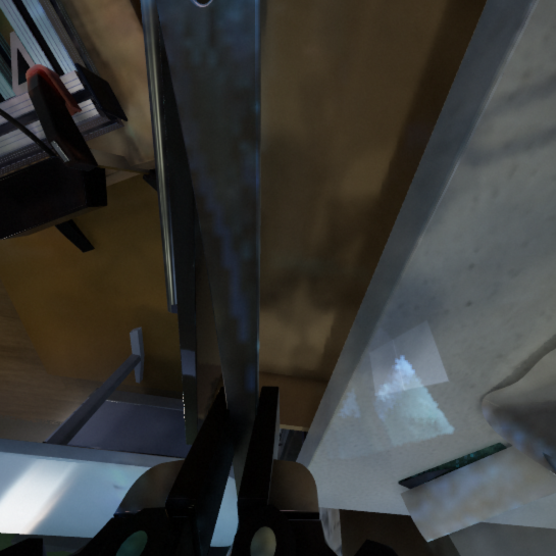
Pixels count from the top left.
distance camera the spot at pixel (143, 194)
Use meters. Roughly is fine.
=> Somewhere near 1.02 m.
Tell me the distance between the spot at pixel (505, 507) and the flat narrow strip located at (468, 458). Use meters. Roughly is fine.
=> Around 0.05 m, point to point.
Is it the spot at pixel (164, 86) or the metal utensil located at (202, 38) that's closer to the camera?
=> That's the metal utensil located at (202, 38).
